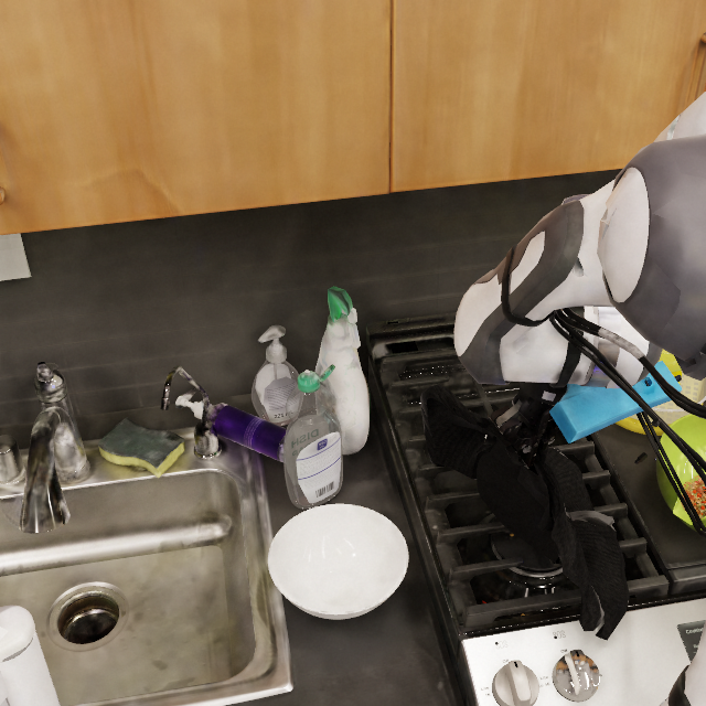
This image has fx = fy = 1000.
Prompt: distance from camera to the white bowl at column 356, row 556? Give it in mm.
Response: ~1307 mm

Prompt: I'd like to know the distance between the faucet spout at column 49, row 511 and the black cloth at column 531, row 507. Give it in mm.
Response: ~565 mm

Prompt: Does the gap between the lens and the point at column 319, row 213 exceed 3000 mm? (Y/N)
Response: N

Prompt: Find the distance between the clear dish soap bottle at column 323, row 471 and the camera. Give it in mm.
Response: ~1375 mm

